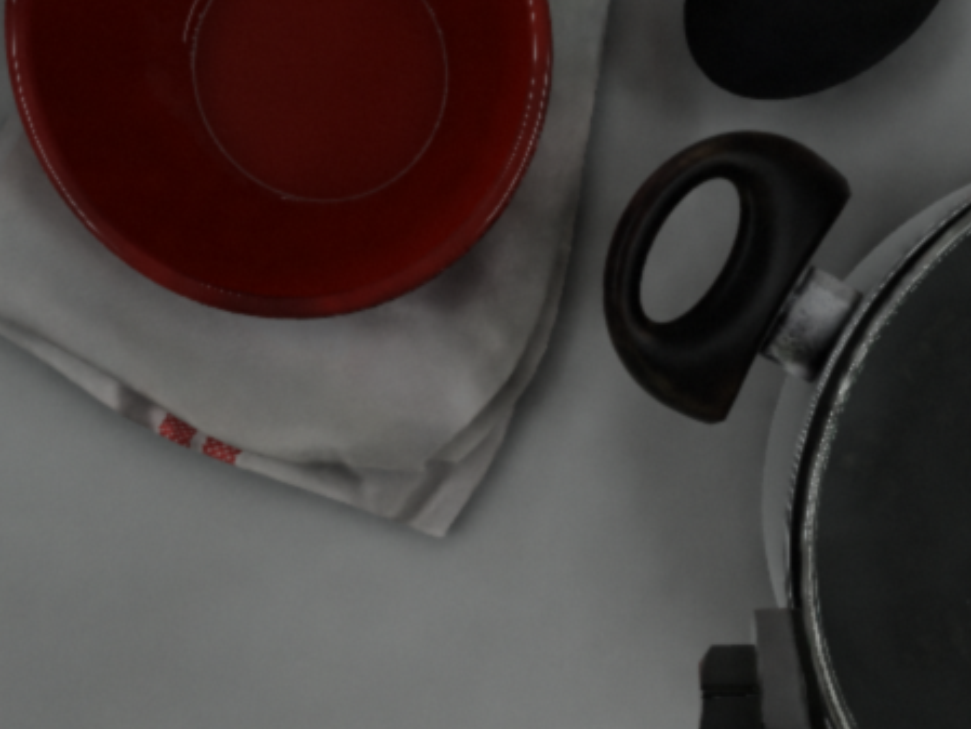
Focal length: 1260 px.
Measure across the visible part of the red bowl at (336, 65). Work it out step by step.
Physical size: about 16.0 cm
Edge pixels: (10, 83), (549, 83)
Apparent size = 549 - 10 = 539 px
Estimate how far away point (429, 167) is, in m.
0.429
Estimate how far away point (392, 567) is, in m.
0.468
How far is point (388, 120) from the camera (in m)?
0.430
